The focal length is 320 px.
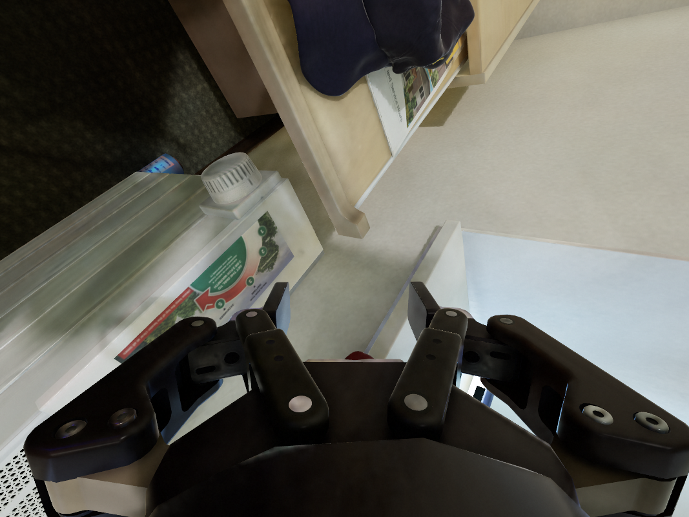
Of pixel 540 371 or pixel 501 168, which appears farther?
pixel 501 168

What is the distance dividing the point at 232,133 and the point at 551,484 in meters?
1.077

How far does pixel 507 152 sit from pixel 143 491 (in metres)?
0.574

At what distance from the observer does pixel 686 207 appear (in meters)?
0.332

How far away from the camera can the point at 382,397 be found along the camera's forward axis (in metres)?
0.078

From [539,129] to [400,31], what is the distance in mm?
370

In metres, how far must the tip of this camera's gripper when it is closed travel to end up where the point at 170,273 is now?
0.227

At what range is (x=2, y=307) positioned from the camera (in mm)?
380

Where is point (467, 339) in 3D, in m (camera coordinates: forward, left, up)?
(0.113, -0.044, -0.029)

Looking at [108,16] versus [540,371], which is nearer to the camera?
[540,371]

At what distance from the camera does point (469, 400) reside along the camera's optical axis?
0.256 ft

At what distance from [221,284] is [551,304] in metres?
0.412

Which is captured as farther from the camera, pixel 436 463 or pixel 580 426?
pixel 580 426

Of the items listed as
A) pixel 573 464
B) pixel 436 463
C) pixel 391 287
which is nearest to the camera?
pixel 436 463

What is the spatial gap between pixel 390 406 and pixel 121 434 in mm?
57

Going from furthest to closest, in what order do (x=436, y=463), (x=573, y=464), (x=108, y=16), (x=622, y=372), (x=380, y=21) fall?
1. (x=108, y=16)
2. (x=622, y=372)
3. (x=380, y=21)
4. (x=573, y=464)
5. (x=436, y=463)

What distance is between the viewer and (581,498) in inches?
2.52

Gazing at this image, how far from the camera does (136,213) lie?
46.4 centimetres

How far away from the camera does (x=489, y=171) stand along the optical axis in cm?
48.3

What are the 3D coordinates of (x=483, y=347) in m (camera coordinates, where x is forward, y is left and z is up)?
(0.112, -0.049, -0.031)

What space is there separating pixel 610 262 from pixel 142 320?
1.518ft

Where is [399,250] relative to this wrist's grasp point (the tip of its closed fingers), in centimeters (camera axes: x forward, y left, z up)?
(25.2, -7.1, 3.0)

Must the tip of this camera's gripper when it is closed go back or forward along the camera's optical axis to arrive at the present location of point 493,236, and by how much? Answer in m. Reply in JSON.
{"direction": "forward", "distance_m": 0.218}

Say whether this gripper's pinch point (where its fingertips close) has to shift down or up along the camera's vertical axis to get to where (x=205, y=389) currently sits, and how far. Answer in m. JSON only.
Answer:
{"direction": "down", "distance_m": 0.027}

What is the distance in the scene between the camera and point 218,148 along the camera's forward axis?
3.075 ft

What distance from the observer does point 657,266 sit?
0.308 m

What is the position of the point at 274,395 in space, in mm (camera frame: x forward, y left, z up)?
(70, 15, -30)
